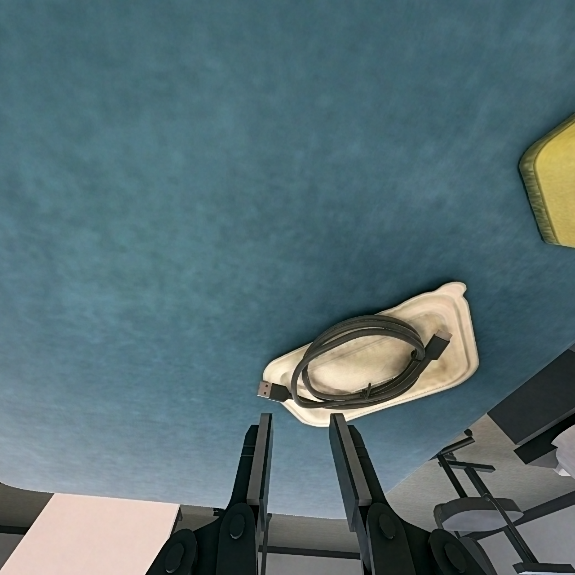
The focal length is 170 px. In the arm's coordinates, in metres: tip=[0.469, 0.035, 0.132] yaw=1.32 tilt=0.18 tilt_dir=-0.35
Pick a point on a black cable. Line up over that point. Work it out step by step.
Black cable: pixel (353, 399)
Where the gripper would land: (298, 353)
Gap right in the image ≈ 0.058 m
Gap up in the image ≈ -0.060 m
Image right, in the arm's axes = (cos(yaw), sin(yaw)) = (cos(1.32), sin(1.32)) = (0.248, 0.969)
Image up, in the arm's axes = (-sin(yaw), cos(yaw)) = (-0.969, 0.248)
Move = gap right × image right + gap up × image up = 0.058 × (0.248, 0.969) + (-0.060) × (-0.969, 0.248) = (0.073, 0.041) m
New position = tip + move = (0.469, 0.035) + (0.073, 0.041) = (0.542, 0.076) m
Distance to move = √(0.073² + 0.041²) = 0.084 m
Lined up to begin with (within 0.02 m)? 0.084 ≥ 0.02, so no
